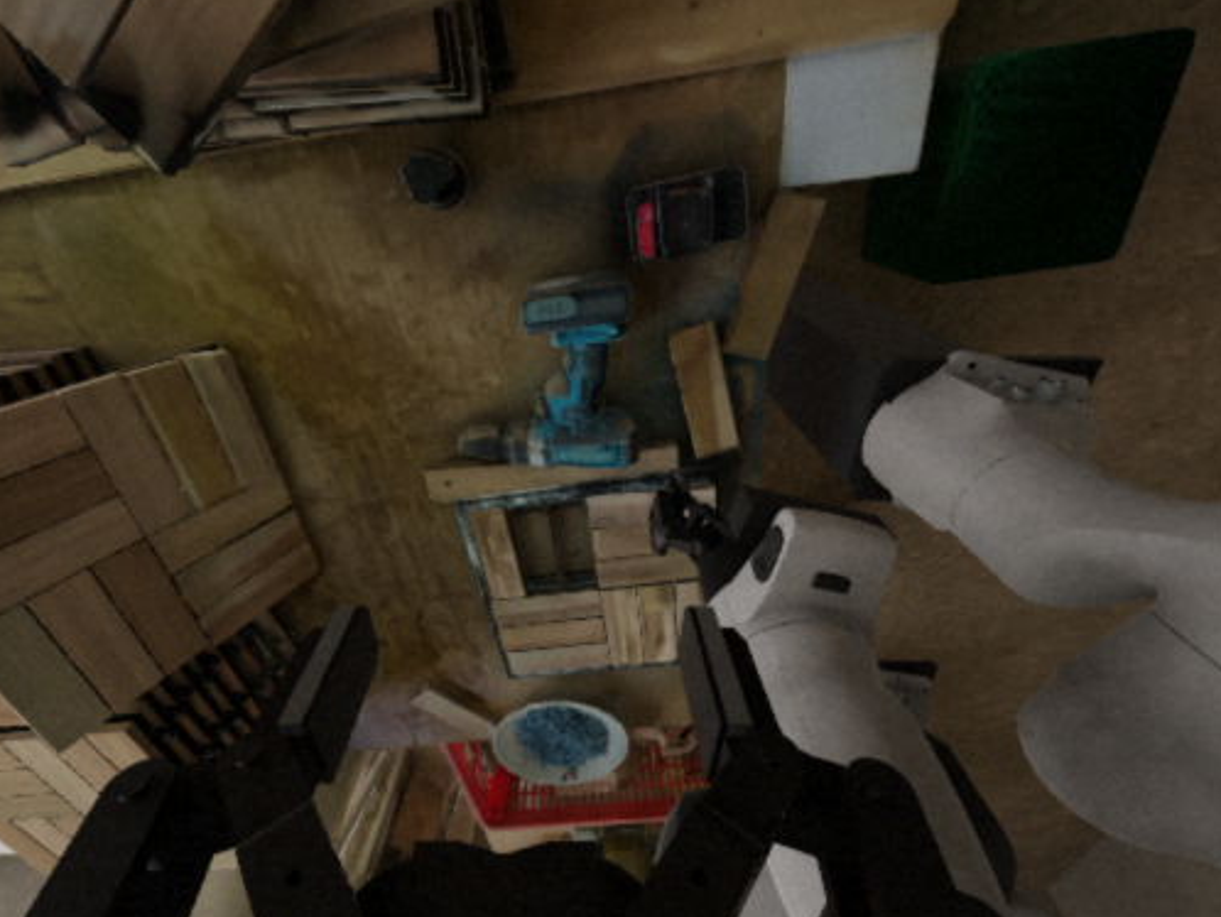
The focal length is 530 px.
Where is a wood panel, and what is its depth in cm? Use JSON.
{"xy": [57, 523], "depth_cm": 45.2}
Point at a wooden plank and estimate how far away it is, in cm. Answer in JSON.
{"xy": [756, 8], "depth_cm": 39.9}
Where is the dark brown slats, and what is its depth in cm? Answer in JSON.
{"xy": [194, 726], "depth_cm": 63.4}
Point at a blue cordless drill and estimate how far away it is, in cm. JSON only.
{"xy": [555, 437], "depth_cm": 54.5}
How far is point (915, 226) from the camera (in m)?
0.996
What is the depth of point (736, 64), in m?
0.426
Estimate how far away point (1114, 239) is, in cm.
93.4
